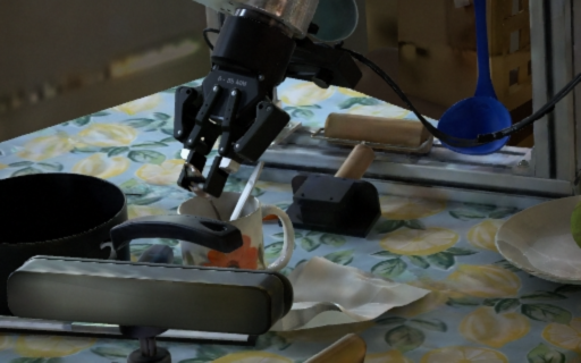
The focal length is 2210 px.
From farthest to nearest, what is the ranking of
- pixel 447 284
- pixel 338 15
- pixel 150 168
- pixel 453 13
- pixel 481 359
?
1. pixel 453 13
2. pixel 150 168
3. pixel 338 15
4. pixel 447 284
5. pixel 481 359

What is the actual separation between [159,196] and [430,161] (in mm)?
313

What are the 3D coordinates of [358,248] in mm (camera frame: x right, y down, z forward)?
(71, 71, 2309)

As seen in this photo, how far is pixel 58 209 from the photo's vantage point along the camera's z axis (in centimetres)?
234.8

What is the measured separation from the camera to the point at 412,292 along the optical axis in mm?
2188

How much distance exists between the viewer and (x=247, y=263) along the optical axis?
85.52 inches

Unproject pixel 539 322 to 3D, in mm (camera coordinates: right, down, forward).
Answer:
(238, 135, 2113)

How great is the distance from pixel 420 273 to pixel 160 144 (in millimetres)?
515

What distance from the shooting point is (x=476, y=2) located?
2347 mm

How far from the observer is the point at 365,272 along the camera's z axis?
223.5 centimetres

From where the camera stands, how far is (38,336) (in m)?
2.171

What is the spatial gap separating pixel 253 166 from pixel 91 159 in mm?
223

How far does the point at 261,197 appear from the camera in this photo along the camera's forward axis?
2.462m

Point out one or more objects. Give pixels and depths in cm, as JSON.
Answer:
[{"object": "white plastic knife", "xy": [242, 200], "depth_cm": 220.6}, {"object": "white napkin", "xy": [327, 280], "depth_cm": 220.8}]

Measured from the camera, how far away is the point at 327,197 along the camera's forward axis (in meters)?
2.330

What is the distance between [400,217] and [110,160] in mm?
406

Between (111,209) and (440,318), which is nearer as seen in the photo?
(440,318)

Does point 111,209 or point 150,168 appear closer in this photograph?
point 111,209
